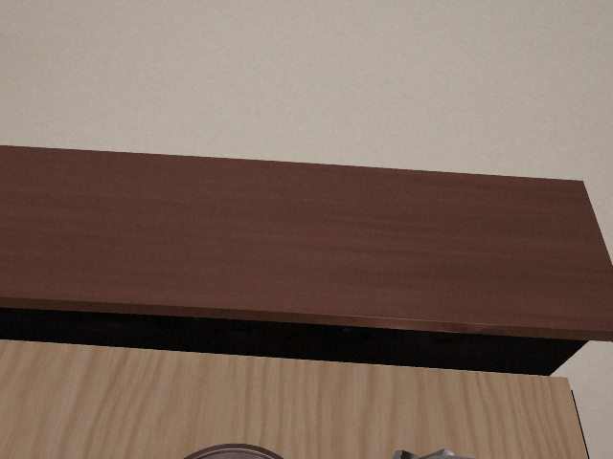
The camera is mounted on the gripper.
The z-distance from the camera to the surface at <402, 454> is 0.304 meters.
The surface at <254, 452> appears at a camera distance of 0.318 meters.
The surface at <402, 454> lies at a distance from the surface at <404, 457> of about 0.002 meters.
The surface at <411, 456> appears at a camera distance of 0.301 meters.
